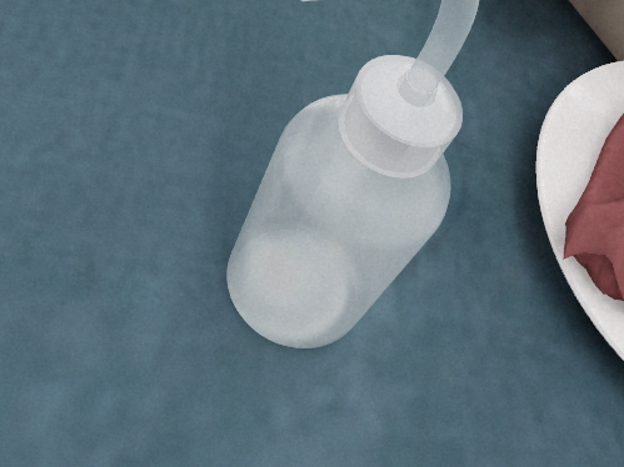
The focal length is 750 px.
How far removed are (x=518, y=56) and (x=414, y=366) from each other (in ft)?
0.597

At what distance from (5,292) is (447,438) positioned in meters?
0.152

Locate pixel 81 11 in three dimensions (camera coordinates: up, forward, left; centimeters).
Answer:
(8.8, 30.2, 9.1)

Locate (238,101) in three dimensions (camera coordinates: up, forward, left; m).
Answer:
(0.053, 0.302, 0.029)

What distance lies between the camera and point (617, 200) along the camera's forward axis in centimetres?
30.2

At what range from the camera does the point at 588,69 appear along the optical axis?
38.0 centimetres

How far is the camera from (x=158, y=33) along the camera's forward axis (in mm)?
308

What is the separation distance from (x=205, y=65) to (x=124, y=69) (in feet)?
0.106

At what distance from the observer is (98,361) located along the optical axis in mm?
235

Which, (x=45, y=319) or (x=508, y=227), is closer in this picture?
(x=45, y=319)

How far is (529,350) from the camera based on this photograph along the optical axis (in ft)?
0.930

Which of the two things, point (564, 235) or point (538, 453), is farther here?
point (564, 235)

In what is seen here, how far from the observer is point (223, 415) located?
0.779 feet

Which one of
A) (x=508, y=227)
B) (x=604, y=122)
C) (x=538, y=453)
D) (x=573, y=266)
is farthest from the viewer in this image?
(x=604, y=122)

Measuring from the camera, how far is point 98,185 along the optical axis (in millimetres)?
265

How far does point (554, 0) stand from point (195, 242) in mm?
254

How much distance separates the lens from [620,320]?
287mm

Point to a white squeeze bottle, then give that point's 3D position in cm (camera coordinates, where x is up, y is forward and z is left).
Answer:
(294, 274), at (-1.1, 21.1, 0.5)
